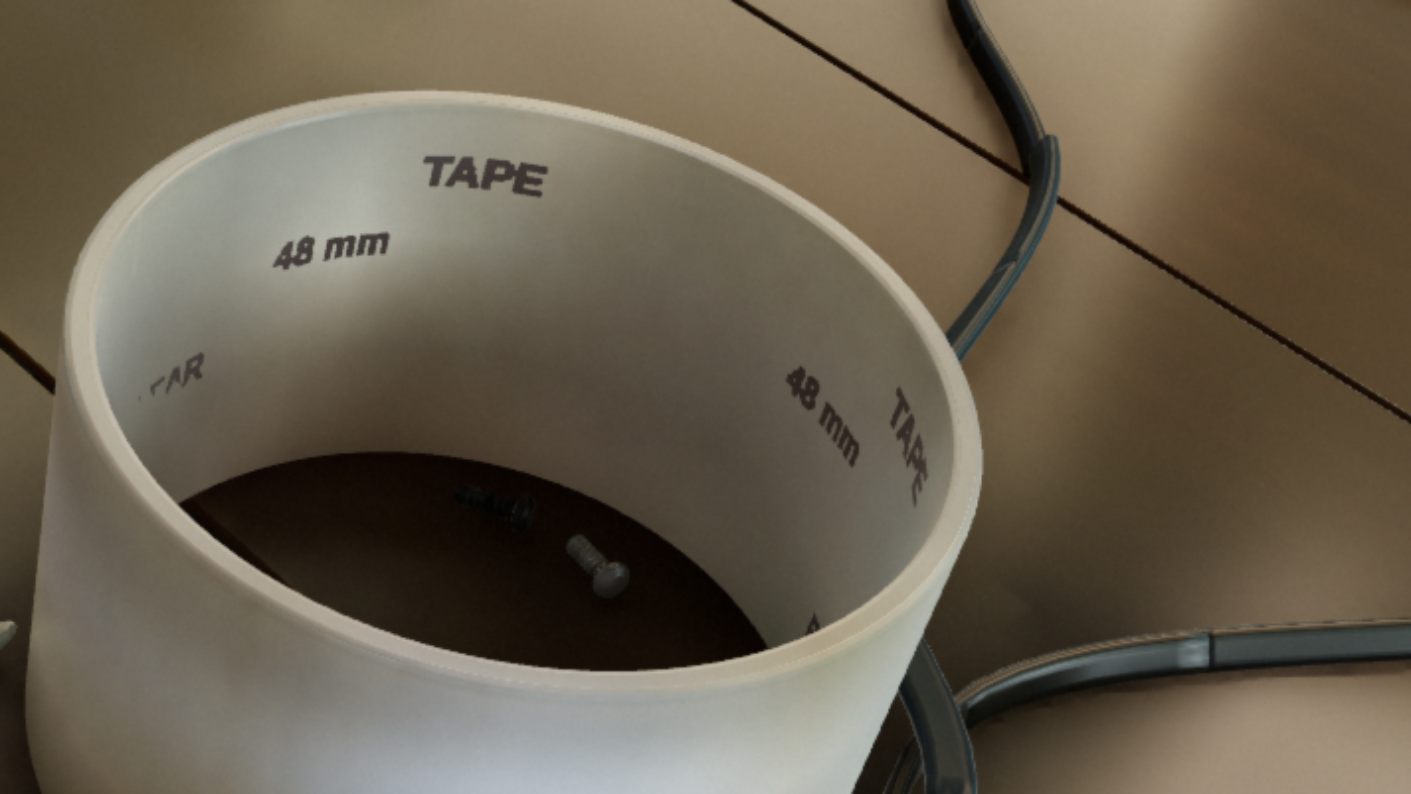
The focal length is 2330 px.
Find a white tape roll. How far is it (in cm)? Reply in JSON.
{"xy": [812, 402], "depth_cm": 24.8}
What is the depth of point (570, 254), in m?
0.259
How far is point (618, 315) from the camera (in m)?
0.261
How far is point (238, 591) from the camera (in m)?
0.189
